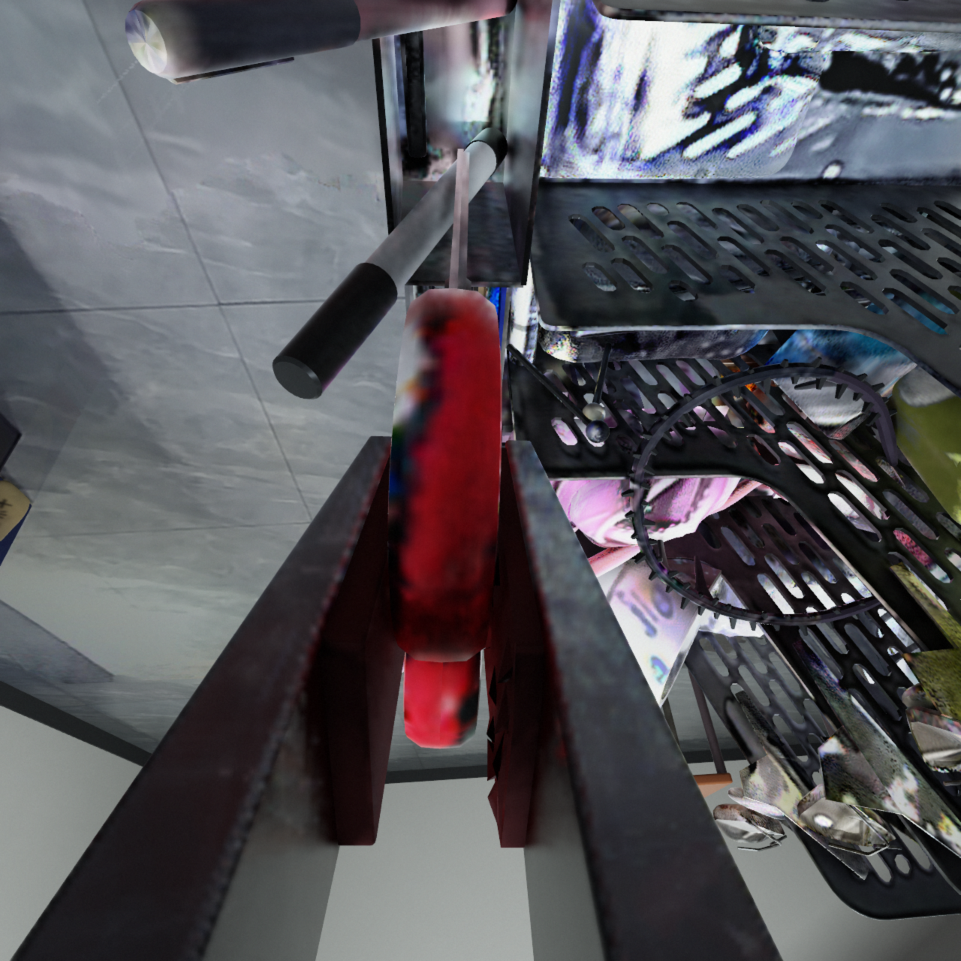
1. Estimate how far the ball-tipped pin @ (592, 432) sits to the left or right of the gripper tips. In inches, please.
2.1 inches right to line up with the ball-tipped pin @ (592, 432).
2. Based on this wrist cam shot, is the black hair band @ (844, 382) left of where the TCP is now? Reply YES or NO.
NO
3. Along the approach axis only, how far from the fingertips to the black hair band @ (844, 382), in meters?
The black hair band @ (844, 382): 0.145 meters.
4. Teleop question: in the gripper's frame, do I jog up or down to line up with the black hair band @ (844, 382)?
To aim directly at the black hair band @ (844, 382), the end effector must shift, in its own frame, down.
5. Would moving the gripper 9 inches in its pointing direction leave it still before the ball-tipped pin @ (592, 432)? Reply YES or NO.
NO
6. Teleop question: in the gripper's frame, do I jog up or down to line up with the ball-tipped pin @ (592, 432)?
In gripper coordinates, the vertical direction toward the ball-tipped pin @ (592, 432) is down.
